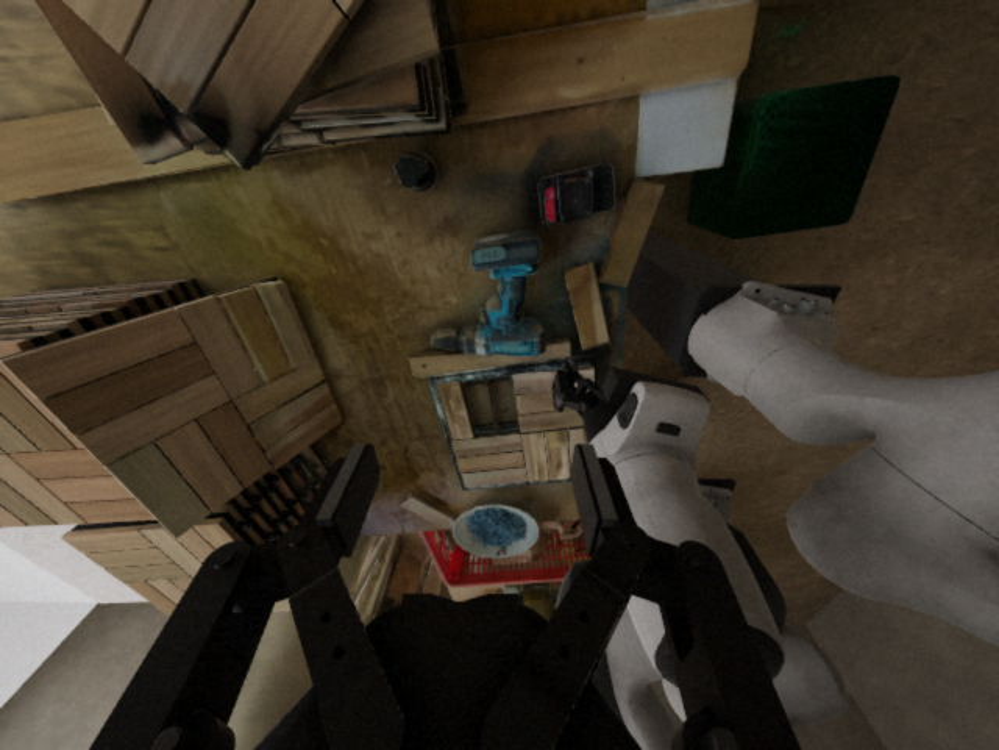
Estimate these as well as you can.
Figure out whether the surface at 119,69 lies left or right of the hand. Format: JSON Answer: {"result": "left"}
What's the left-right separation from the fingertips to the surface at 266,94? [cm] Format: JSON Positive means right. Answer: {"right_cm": -17}
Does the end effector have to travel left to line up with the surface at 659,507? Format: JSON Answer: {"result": false}
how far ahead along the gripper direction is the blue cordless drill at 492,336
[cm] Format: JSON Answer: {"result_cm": 38}
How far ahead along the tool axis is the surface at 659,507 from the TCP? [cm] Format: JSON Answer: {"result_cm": 4}
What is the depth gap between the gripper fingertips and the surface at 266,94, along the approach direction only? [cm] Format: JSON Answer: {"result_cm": 23}
